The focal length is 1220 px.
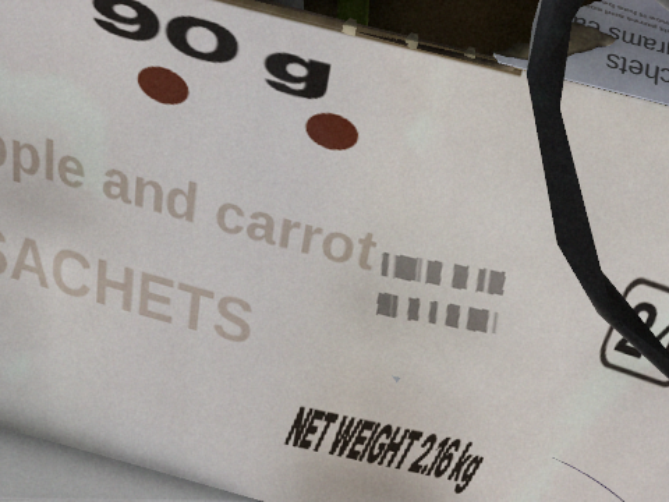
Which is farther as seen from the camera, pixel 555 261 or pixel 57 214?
pixel 57 214

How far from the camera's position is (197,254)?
0.905 feet

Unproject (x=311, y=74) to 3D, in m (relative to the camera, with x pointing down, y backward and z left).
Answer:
(-0.035, -0.244, 0.005)

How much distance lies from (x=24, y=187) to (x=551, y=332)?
123mm

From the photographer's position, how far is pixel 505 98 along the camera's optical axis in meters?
0.238

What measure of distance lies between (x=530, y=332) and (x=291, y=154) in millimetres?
66

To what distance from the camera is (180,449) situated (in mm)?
313

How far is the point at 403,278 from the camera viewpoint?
26.7 cm

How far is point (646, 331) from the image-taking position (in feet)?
0.514

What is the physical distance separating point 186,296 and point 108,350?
3.0cm

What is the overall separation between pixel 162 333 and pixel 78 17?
0.264 ft

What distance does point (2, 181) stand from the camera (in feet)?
0.914

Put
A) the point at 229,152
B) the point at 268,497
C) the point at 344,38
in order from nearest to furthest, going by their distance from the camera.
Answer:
the point at 344,38, the point at 229,152, the point at 268,497

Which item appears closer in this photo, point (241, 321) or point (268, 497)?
point (241, 321)

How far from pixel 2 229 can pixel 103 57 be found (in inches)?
2.23

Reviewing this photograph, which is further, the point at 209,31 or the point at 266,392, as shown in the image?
the point at 266,392

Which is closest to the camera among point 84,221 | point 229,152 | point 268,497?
point 229,152

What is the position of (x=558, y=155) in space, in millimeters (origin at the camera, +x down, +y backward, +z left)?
(-12, -149, -27)

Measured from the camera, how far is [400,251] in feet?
0.863

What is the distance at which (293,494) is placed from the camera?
1.026ft

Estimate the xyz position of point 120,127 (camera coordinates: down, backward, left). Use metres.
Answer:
(-0.026, -0.262, 0.046)

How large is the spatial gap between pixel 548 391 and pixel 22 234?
126 millimetres

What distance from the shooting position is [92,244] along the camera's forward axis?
28.2 cm
